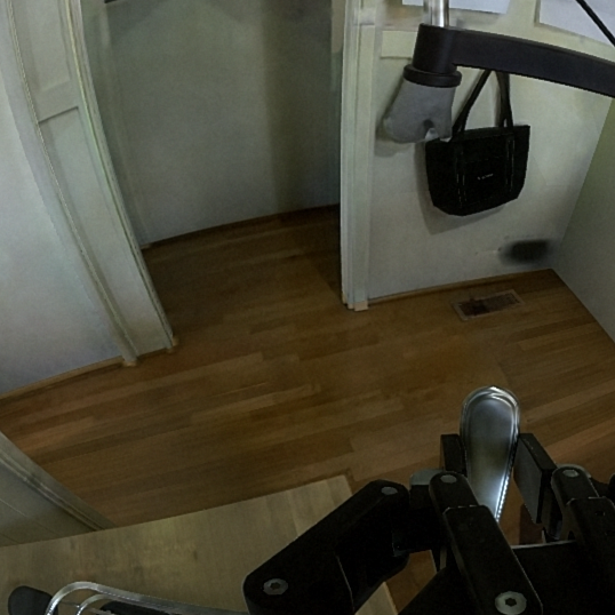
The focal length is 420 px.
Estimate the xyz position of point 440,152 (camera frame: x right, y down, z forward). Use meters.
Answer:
(0.454, -0.580, 1.407)

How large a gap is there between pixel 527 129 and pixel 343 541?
5.638ft

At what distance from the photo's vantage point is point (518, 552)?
0.074 m

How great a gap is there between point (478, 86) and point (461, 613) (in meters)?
1.549

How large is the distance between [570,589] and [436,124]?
1.432 meters

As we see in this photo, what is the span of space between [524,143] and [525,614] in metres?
1.737

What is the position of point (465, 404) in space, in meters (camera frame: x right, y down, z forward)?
(0.059, 0.036, 0.145)

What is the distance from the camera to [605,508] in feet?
0.239

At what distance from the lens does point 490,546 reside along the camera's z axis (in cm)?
7.0

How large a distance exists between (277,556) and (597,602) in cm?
7.0

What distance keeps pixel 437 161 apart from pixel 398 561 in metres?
1.537

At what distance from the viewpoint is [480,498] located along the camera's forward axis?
0.474 feet

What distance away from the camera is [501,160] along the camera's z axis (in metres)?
1.432

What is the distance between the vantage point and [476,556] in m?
0.068

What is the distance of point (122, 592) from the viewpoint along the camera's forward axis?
24.8 centimetres

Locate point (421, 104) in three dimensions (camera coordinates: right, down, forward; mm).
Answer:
(333, -683, 1243)

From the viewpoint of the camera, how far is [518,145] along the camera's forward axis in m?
1.412

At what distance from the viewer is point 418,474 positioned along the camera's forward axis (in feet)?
0.412
